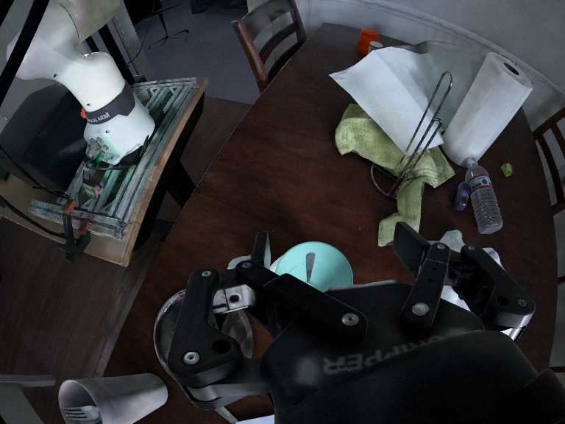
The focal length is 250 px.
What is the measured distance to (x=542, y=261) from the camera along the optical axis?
0.388 m

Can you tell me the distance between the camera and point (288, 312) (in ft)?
0.321

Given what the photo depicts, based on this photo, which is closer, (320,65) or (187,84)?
(187,84)

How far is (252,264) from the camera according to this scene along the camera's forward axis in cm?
11.3

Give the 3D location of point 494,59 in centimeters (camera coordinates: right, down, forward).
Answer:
(41.9, -30.0, 29.6)

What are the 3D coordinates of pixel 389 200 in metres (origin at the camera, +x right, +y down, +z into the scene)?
(0.224, -0.024, 0.487)

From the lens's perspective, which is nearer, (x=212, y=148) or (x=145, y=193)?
(x=145, y=193)

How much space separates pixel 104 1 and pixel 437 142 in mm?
748

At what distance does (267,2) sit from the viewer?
65.3cm

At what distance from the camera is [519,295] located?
66mm

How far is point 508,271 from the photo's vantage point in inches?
15.49

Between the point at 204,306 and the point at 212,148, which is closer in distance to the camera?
the point at 204,306

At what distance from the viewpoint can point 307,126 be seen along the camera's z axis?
58.5 centimetres

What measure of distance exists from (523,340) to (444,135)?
0.551 m

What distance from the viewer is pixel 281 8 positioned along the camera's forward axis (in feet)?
2.347

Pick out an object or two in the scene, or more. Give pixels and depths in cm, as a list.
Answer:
- chair [561, 202]: 49.9 cm
- clear plastic bottle [477, 182]: 43.9 cm
- wire utensil [445, 72]: 27.0 cm

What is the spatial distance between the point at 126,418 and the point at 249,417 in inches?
8.12

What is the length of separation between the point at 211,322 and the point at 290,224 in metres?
0.391
